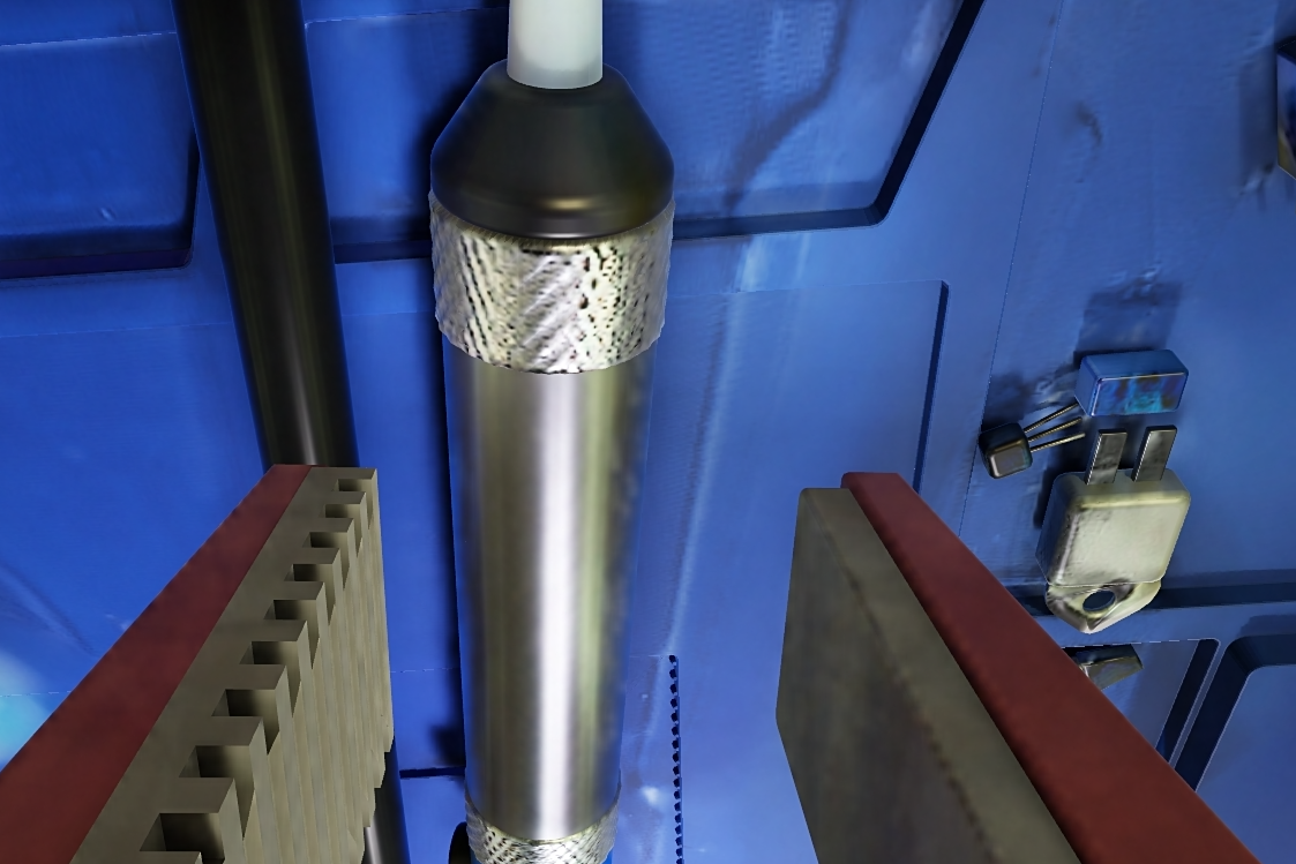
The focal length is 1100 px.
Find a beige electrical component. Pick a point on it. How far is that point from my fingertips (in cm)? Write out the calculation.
Where the fingertips would meet: pixel (587, 605), depth ~ 7.4 cm
Beige electrical component: pixel (1126, 557), depth ~ 12.0 cm
Forward = object depth - fingertip depth = 12.0 - 7.4 = 4.6 cm
Right of the fingertips ~ 5.8 cm
Down from the fingertips ~ -0.3 cm
Distance = sqrt(forward**2 + right**2 + down**2) = sqrt(4.6**2 + 5.8**2 + (-0.3)**2) = 7.4 cm
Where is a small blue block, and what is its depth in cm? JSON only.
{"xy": [1159, 390], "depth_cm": 10.8}
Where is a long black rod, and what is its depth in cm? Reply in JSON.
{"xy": [249, 159], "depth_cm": 8.4}
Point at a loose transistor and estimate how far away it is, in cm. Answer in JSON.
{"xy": [1004, 456], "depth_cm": 11.3}
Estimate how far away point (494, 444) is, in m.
0.092
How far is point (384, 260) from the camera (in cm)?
10.0
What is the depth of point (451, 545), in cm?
12.5
